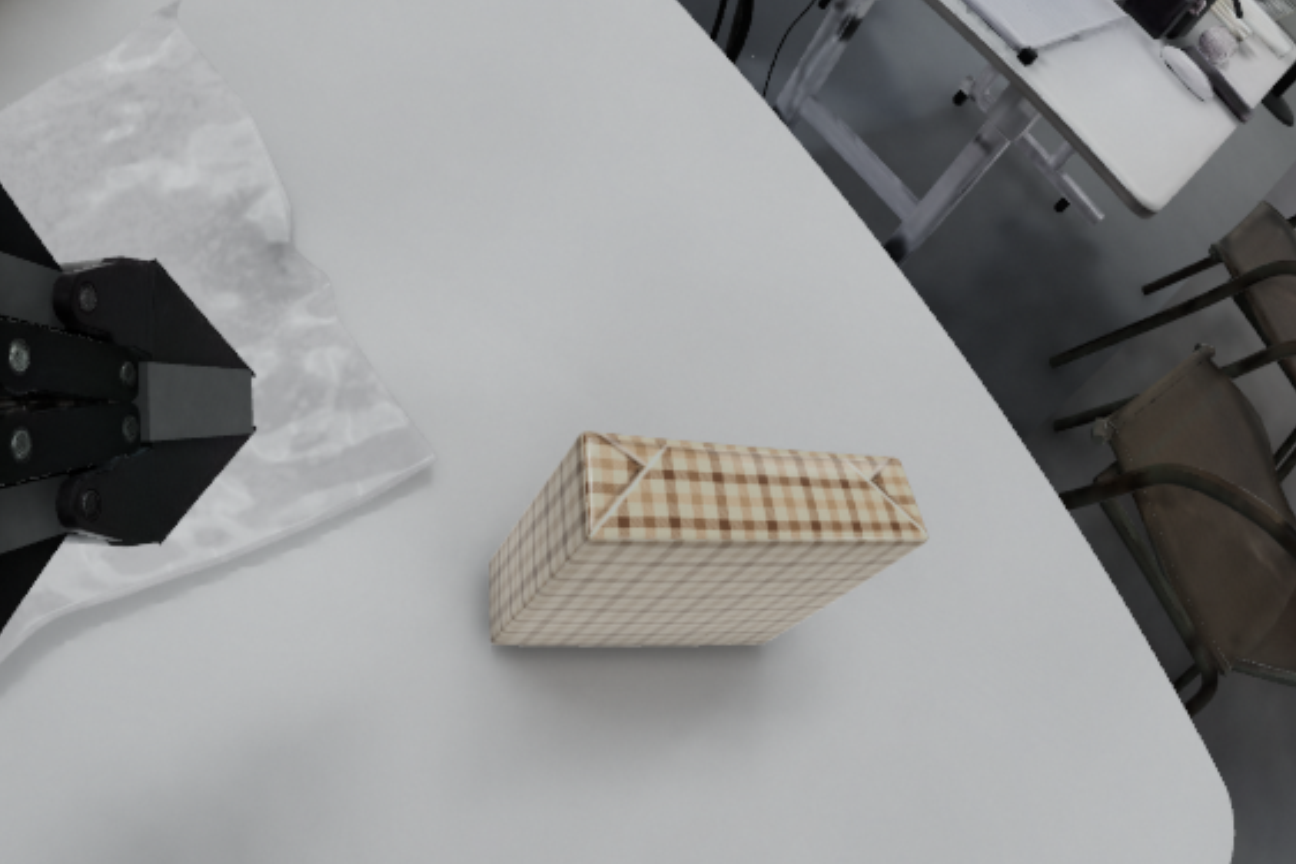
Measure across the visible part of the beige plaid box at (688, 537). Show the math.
Real span ≈ 12.5 cm
Opposite edges: (505, 537), (929, 537)
Span in the image = 929 - 505 = 424 px
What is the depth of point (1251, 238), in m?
1.336
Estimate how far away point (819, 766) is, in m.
0.297
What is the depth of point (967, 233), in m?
1.725
